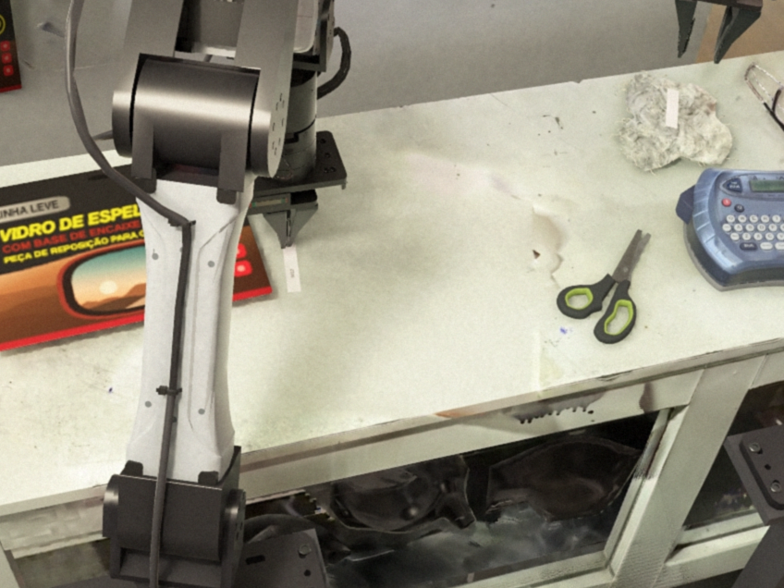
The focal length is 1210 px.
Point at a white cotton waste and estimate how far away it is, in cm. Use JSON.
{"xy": [716, 142], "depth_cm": 123.3}
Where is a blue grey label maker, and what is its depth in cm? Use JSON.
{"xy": [720, 214], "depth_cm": 112.3}
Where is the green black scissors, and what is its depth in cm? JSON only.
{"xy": [601, 292], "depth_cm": 110.9}
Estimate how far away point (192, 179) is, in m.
0.71
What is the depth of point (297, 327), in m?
1.07
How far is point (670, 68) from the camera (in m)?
1.32
